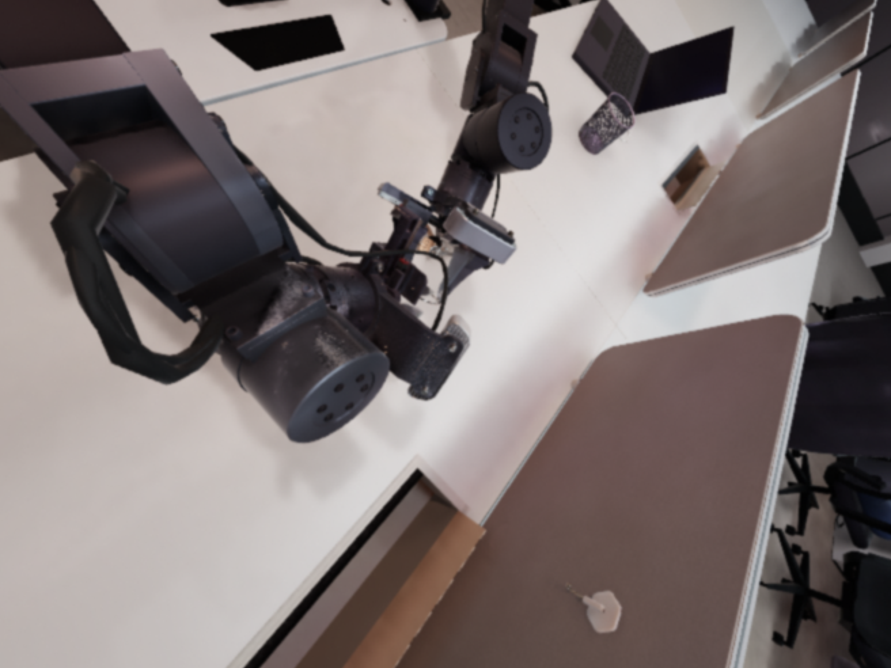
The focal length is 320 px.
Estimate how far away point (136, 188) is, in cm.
10.8
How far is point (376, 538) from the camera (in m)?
0.521
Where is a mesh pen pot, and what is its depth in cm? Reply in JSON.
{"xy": [590, 140], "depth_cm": 79.1}
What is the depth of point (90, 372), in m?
0.330
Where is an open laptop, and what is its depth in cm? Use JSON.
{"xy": [625, 64], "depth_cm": 96.6}
